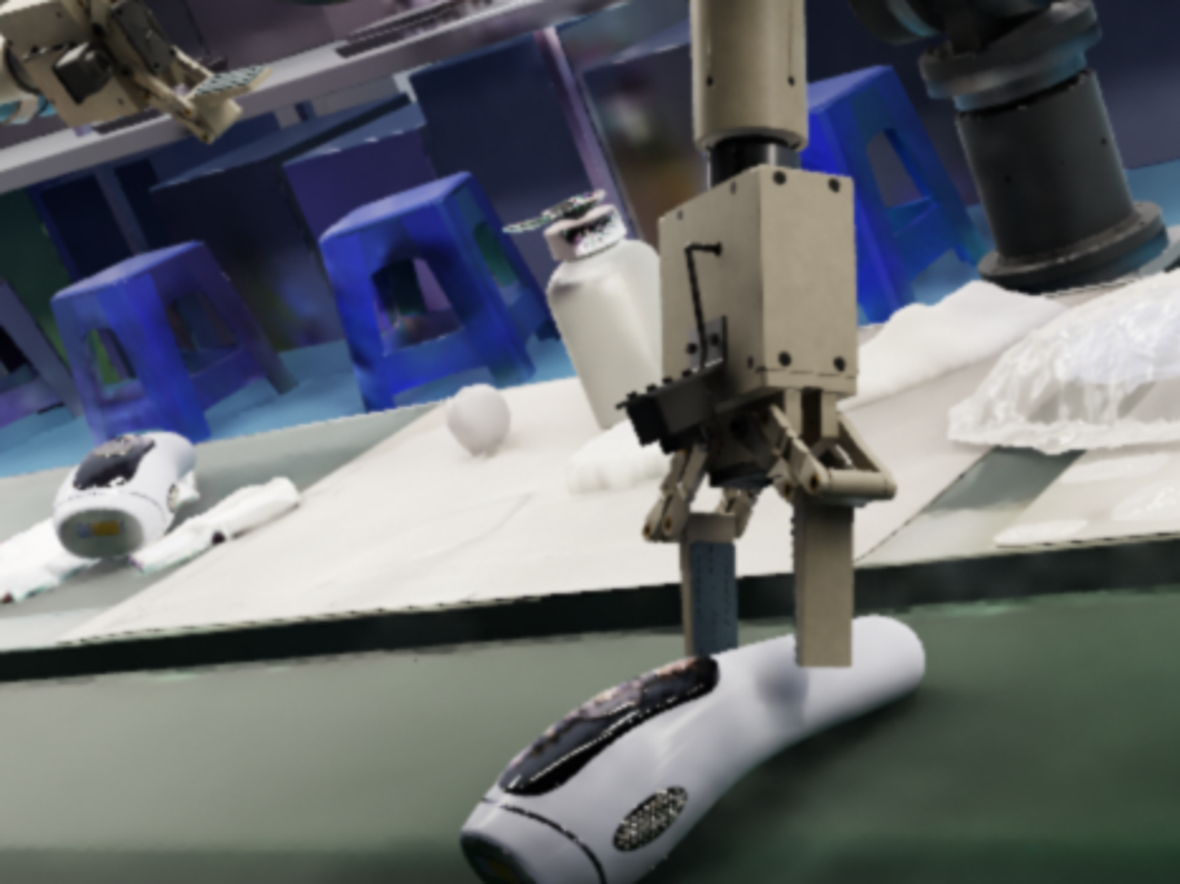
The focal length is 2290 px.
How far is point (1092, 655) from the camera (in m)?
0.87
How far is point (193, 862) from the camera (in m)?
0.99
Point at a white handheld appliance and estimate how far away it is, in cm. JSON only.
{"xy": [607, 829], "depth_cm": 78.1}
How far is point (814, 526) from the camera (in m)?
0.81
